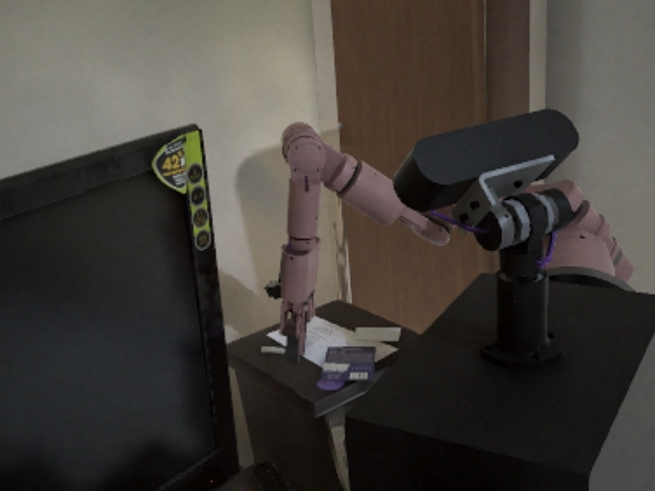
Prompt: What's the camera depth reading for the blue battery packet at <357, 361>, in feet? Reply in plain English.
Response: The blue battery packet at <357, 361> sits about 4.6 feet away.

Prompt: Depth reading at the long black remote at <267, 477>, in feet? Reply in plain English.
Response: Roughly 4.9 feet.

Prompt: distance camera the spot at pixel <643, 241>
Use feet. Reply in plain English.
Response: It's roughly 7.4 feet from the lens.

Prompt: What's the z-distance of the spot at pixel <561, 72> from the camera, in feet? Reply in plain English.
Response: Somewhere near 7.5 feet.

